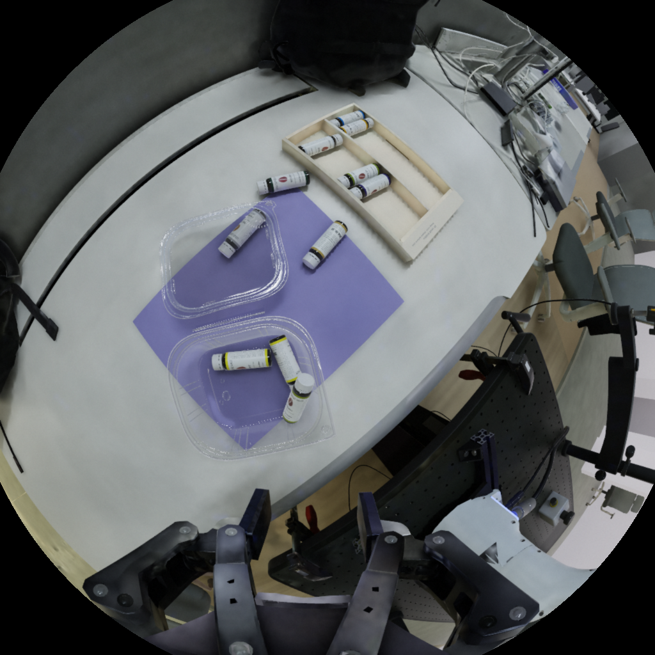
Measure the sideways offset of the bottle at (293, 407) from the jaws.
A) 0.03 meters to the left
B) 0.03 meters to the right
A
Are the gripper fingertips closer than 0.1 meters to the point at (370, 407)?
A) No
B) Yes
A
pointing at the point at (327, 237): required horizontal and vertical move
A) 0.01 meters to the right and 0.24 meters down
B) 0.01 meters to the right and 0.24 meters up
B
What horizontal-and-vertical displacement aligns the gripper with the point at (421, 394)?
A) 0.16 meters to the right and 0.01 meters up
B) 0.16 meters to the left and 0.01 meters up
A
Quick check: fingertips to the bottle at (293, 407), along the approach axis, how far?
A) 0.08 meters
B) 0.18 meters
C) 0.38 meters
B
